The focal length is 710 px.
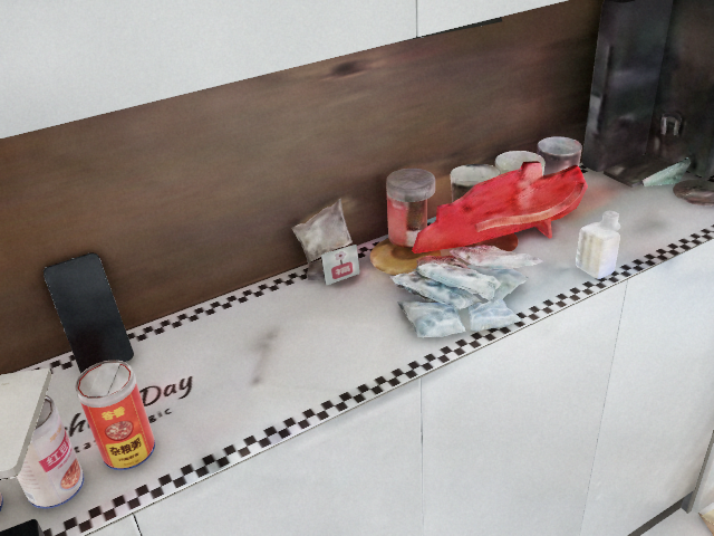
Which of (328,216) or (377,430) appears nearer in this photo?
(377,430)

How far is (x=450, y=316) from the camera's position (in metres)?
1.021

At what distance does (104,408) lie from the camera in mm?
792

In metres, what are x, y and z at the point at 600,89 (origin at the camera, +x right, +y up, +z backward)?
(0.454, 0.331, -1.317)

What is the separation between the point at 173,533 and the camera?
33.50 inches

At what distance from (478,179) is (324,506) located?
0.629 m

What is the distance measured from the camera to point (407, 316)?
1.044m

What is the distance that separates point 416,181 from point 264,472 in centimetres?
52.7

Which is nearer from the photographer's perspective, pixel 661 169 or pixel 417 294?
pixel 417 294

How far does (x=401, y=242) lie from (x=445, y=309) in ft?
0.674

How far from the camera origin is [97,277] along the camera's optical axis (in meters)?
0.987

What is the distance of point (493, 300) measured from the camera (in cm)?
104.5

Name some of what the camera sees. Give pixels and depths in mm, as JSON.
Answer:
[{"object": "snack bag", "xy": [423, 317], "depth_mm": 1023}, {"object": "black phone", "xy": [94, 306], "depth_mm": 987}, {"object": "red snack can", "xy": [123, 451], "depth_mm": 833}, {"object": "red decoration", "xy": [533, 194], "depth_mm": 1196}]

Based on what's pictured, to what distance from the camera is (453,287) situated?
3.439 ft

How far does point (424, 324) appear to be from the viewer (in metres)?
1.010

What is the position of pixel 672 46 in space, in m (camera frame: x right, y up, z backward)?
(0.588, 0.413, -1.319)

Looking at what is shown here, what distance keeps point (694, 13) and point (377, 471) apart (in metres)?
0.970

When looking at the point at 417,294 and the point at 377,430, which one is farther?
the point at 417,294
